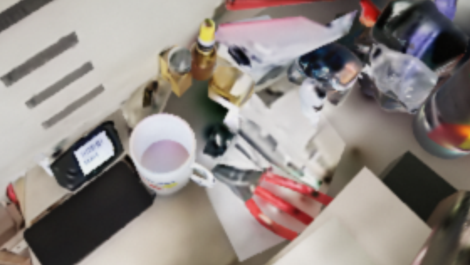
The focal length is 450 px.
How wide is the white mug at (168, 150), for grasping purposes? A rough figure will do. 0.08 metres
